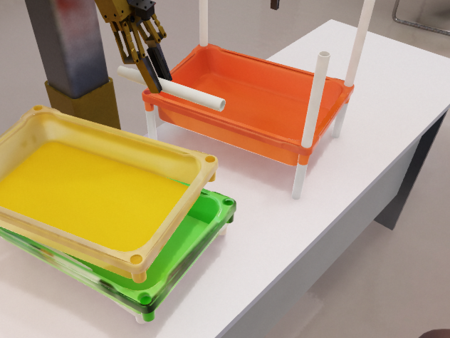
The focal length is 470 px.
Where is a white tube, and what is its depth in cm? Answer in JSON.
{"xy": [213, 103], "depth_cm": 82.0}
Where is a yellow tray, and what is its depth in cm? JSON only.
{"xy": [129, 217], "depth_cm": 90.0}
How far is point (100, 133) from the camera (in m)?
0.979
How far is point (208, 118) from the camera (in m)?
1.085
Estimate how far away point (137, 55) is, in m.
0.793
